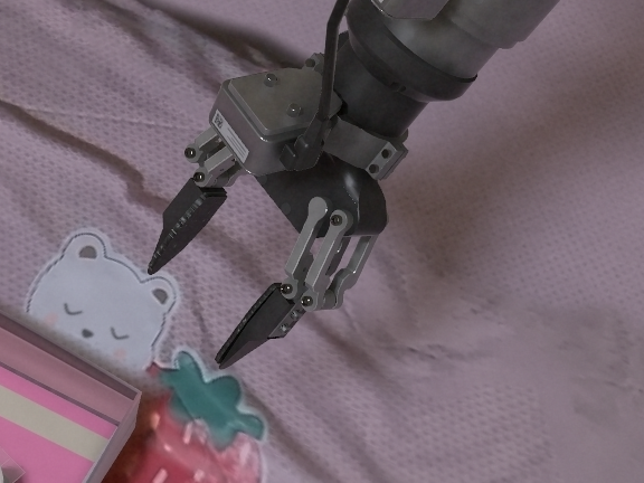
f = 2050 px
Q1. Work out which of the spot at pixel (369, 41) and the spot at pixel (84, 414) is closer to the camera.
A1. The spot at pixel (369, 41)

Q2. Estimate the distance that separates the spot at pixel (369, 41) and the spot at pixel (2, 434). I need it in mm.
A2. 339 millimetres

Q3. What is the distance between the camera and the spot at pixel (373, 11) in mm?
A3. 940 millimetres

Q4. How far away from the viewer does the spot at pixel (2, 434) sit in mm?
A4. 1124 millimetres

